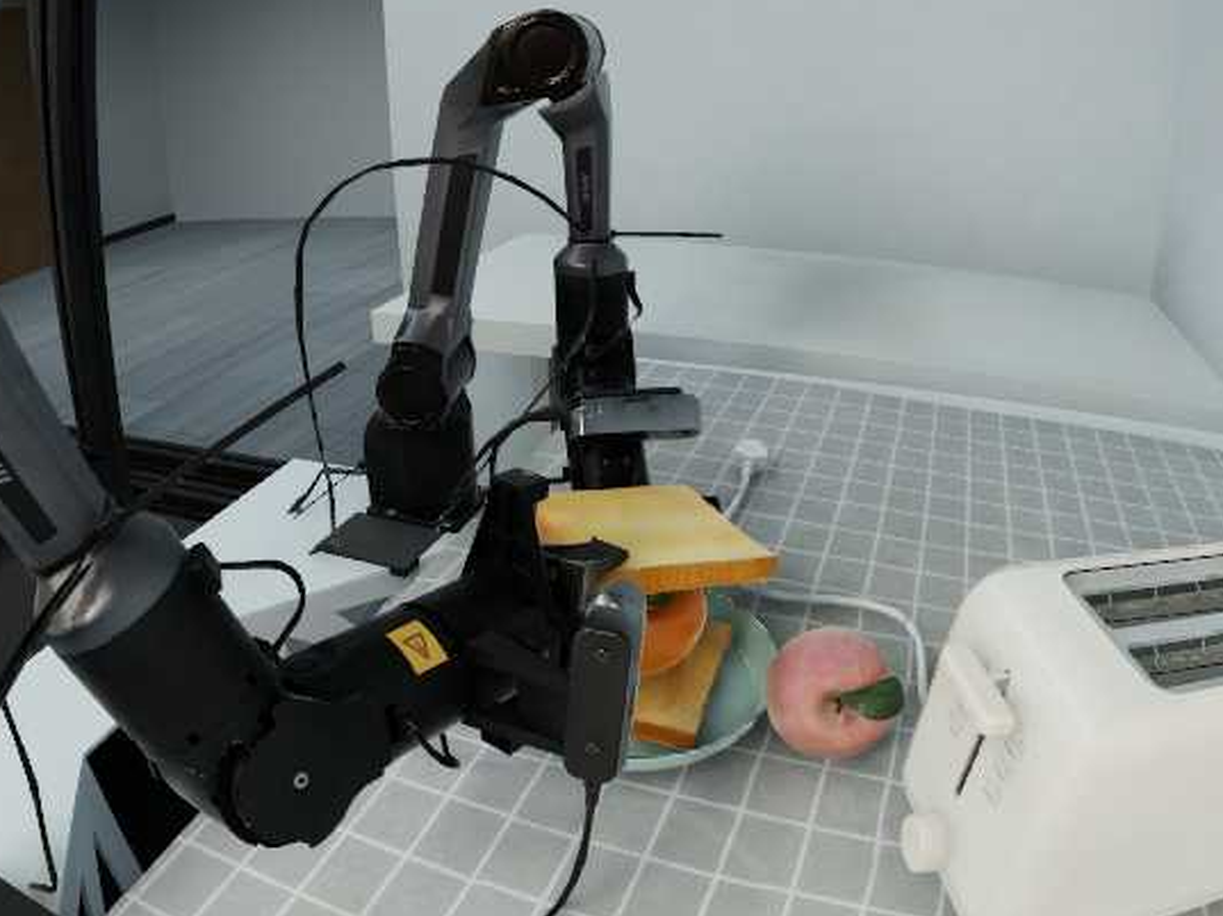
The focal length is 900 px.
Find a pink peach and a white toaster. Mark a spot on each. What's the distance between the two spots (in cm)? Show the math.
Pink peach: at (827, 682), depth ≈ 46.6 cm
White toaster: at (1128, 721), depth ≈ 28.1 cm
Difference in the image plane ≈ 7.2 cm
Depth difference = 46.6 - 28.1 = 18.5 cm
Straight-line distance = sqrt(difference in the image plane^2 + depth difference^2) = sqrt(7.2^2 + 18.5^2) = 19.9 cm
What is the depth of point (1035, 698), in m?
0.316
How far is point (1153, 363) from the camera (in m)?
1.042
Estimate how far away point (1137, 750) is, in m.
0.279
